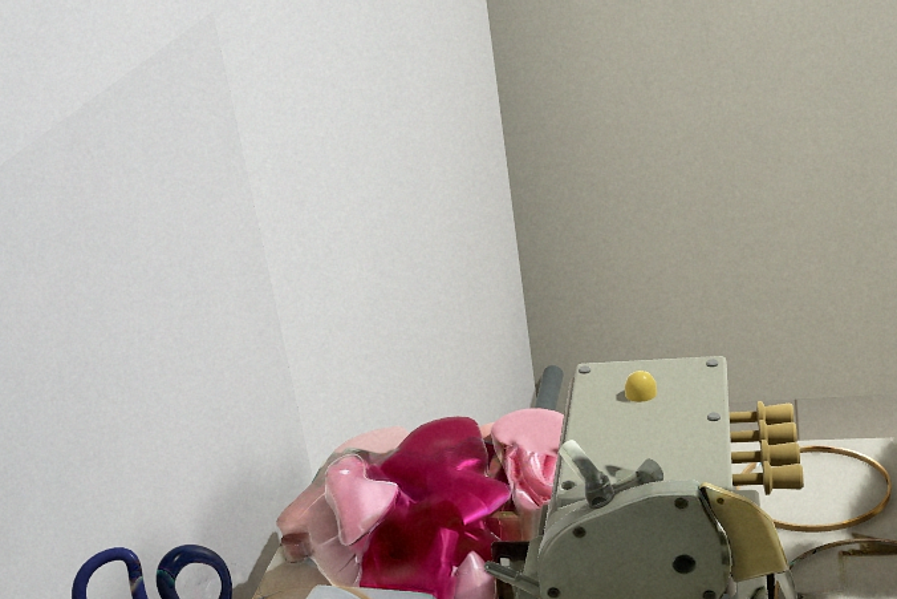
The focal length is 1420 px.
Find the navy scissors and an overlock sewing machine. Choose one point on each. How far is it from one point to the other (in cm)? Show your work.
Navy scissors: at (166, 569), depth ≈ 87.5 cm
Overlock sewing machine: at (563, 595), depth ≈ 84.4 cm
Gap in the image plane ≈ 24.7 cm
Depth gap = 87.5 − 84.4 = 3.1 cm
Distance = √(gap in the image plane² + depth gap²) = √(24.7² + 3.1²) = 24.9 cm
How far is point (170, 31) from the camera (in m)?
1.214
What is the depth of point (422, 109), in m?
2.132
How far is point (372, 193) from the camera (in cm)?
183.2
